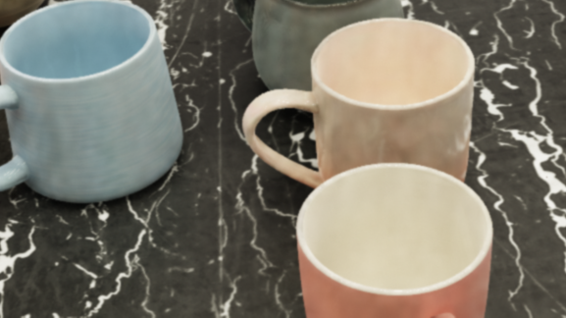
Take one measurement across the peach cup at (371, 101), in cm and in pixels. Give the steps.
Actual size ~ 11.9 cm
Endpoints: (247, 108), (472, 97)
Size in the image = sqrt((472 - 247)**2 + (108 - 97)**2) = 225 px
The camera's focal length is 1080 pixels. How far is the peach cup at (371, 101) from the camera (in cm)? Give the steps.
Distance = focal length * actual size / size in the image = 1080 * 11.9 / 225 = 57.1 cm
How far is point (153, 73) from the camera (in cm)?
61.5
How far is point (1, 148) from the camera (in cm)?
68.2
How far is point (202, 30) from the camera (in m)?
0.782
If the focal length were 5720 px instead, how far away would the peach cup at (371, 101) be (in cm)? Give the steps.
Distance = focal length * actual size / size in the image = 5720 * 11.9 / 225 = 302.5 cm
